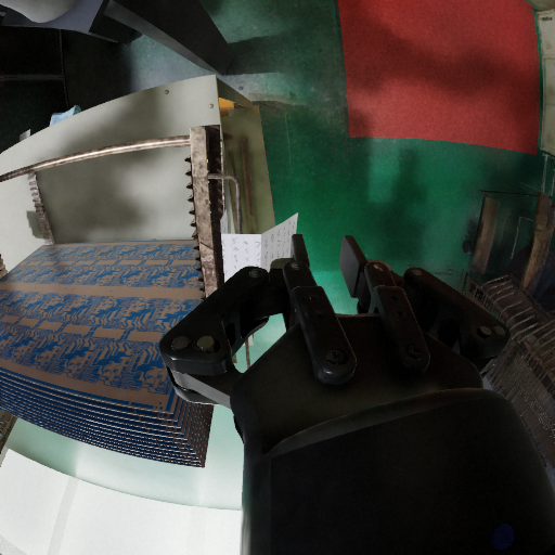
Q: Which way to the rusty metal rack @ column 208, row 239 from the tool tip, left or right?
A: Left.
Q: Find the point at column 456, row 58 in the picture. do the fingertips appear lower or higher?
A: Lower.
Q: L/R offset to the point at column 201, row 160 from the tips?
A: 100 millimetres left.
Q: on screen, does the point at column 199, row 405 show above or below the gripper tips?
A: Below.
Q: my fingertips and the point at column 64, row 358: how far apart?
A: Approximately 308 millimetres.
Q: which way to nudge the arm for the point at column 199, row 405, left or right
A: Left.
